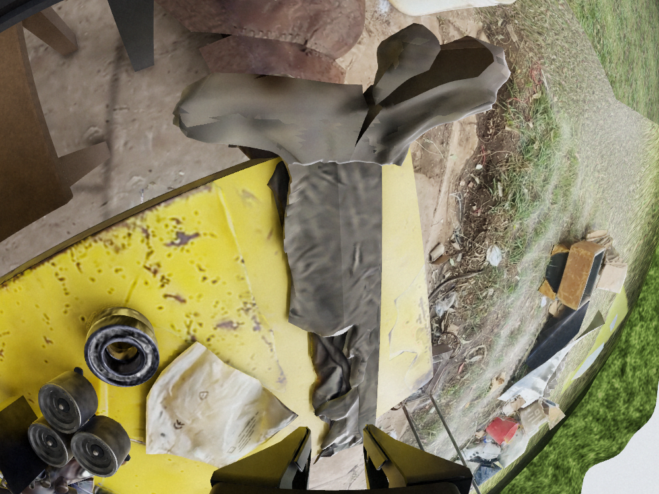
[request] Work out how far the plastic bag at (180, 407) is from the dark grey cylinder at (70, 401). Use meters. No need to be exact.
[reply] ~0.10 m
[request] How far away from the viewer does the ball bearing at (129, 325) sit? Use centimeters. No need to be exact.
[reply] ~18 cm
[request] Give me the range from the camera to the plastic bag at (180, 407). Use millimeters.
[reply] ~242 mm
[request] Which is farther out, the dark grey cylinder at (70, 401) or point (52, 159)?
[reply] point (52, 159)
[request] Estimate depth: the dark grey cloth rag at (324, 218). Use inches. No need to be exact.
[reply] ~10 in
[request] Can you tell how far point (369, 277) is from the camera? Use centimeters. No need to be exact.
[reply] ~29 cm
